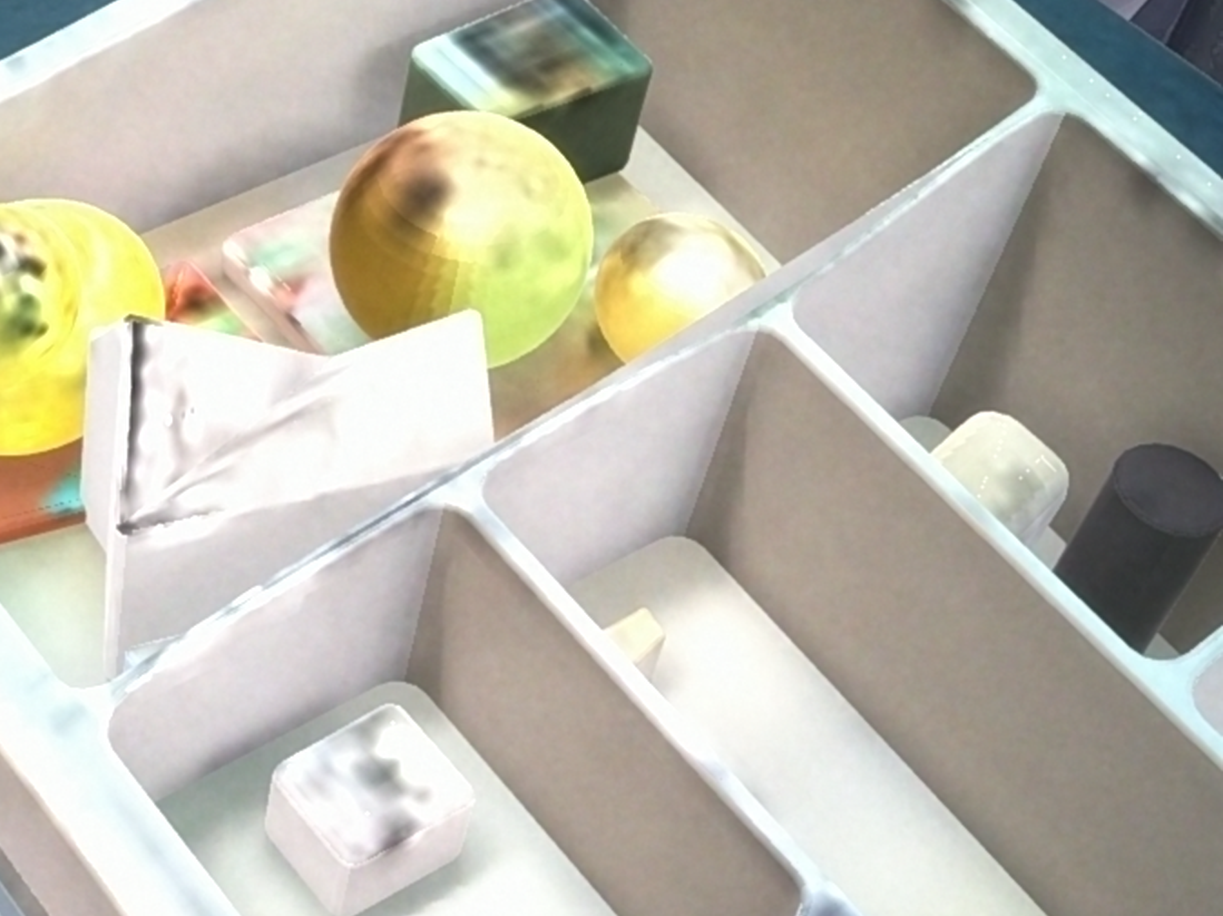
**How much jaw opening does the white die require? Reply in plain English.**
Looks like 0.9 in.

**Between the yellow ball at x=445, y=236 and the white die at x=352, y=809, how far is it? Reply in plain English.**
Somewhere around 2.9 in.

